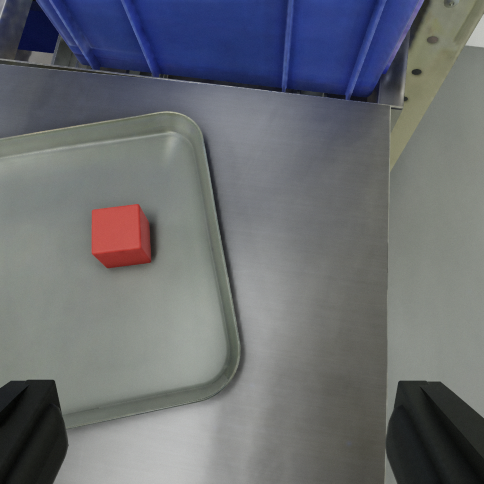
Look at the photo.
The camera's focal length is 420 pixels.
To pick up the red block at (118, 225), how wide is it across? Answer in cm. Number only. 4.9
what depth is the red block at (118, 225) at
Answer in cm. Number only. 31.8
